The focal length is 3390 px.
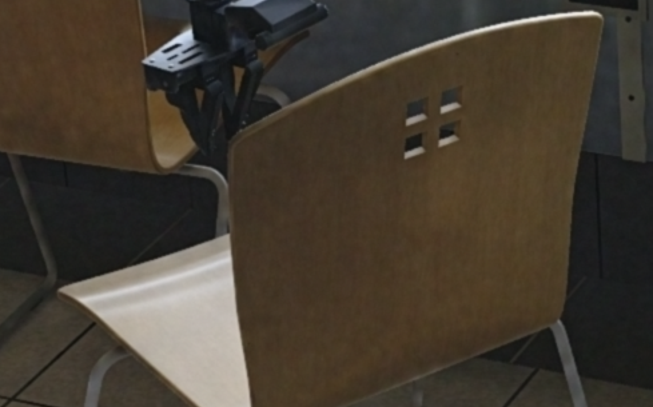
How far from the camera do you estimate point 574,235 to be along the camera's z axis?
4465 millimetres

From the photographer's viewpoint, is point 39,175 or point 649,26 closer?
point 649,26

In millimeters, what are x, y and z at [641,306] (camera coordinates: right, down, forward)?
(409, 133, 4403)

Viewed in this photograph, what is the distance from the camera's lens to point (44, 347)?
4.43 metres

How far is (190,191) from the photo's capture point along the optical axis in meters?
4.74

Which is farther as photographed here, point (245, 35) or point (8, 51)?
point (8, 51)

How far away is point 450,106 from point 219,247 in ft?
1.79

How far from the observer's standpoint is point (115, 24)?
3.76m

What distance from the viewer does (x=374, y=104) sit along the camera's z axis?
124.08 inches

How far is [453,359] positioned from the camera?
3.42 m

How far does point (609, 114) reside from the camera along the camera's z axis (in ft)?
14.30

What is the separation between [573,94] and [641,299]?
113.3 centimetres

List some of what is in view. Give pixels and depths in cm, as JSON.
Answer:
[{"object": "wooden chair", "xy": [325, 232], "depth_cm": 321.6}]

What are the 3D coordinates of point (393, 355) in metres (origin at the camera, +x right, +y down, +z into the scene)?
(0.066, 0.151, 3.357)

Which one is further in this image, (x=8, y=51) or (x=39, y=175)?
(x=39, y=175)

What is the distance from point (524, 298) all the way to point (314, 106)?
1.373 feet

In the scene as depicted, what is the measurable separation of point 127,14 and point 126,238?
0.97 m

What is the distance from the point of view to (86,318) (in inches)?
176.72
